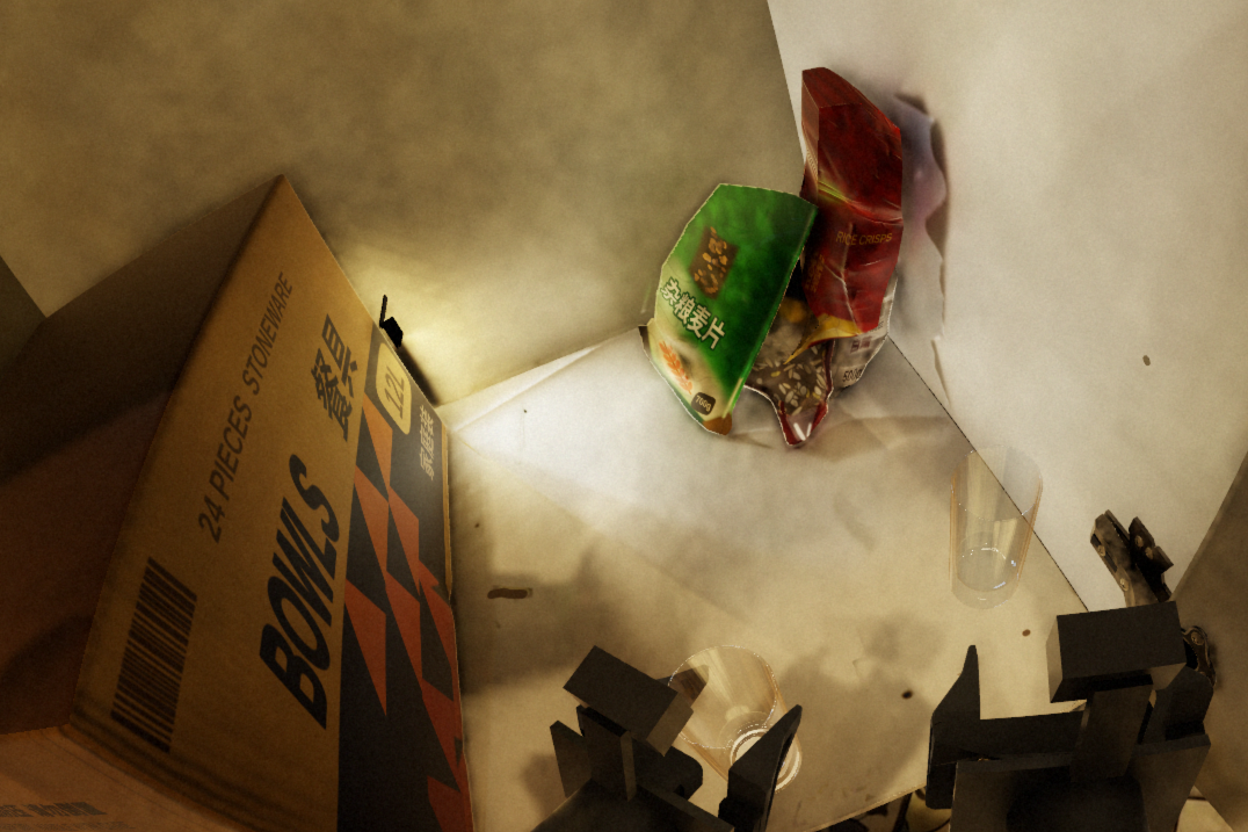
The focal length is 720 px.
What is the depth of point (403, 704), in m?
0.430
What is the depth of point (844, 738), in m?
0.426
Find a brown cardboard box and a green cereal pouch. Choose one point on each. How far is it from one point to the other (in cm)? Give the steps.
Brown cardboard box: pixel (256, 539), depth ≈ 35.5 cm
Green cereal pouch: pixel (734, 297), depth ≈ 63.5 cm
Difference in the image plane ≈ 33.4 cm
Depth difference = 63.5 - 35.5 = 28.0 cm
Straight-line distance = √(difference in the image plane² + depth difference²) = √(33.4² + 28.0²) = 43.6 cm
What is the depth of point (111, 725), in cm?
19.5
